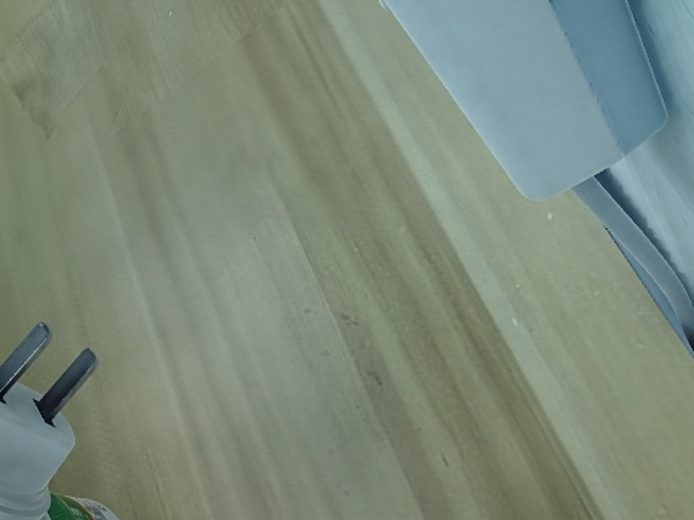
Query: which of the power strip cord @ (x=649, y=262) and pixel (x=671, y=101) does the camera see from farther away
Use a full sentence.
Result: Of the power strip cord @ (x=649, y=262) and pixel (x=671, y=101), the camera is farther from the power strip cord @ (x=649, y=262).
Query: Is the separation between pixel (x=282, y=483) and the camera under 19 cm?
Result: No.
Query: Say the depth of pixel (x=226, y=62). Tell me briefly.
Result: Pixel (x=226, y=62) appears at a camera distance of 47.1 cm.
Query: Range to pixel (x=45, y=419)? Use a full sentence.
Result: Seen from the camera, pixel (x=45, y=419) lies at a depth of 19.3 cm.
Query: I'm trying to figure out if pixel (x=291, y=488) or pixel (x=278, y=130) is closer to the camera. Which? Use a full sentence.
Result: In this photo, of pixel (x=291, y=488) and pixel (x=278, y=130), the one closer to the camera is pixel (x=291, y=488).
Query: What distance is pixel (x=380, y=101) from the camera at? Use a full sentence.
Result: From where the picture was taken, pixel (x=380, y=101) is about 41.7 cm away.
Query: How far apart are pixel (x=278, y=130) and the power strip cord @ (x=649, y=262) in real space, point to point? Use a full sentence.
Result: Between pixel (x=278, y=130) and the power strip cord @ (x=649, y=262), the distance is 21.4 cm.
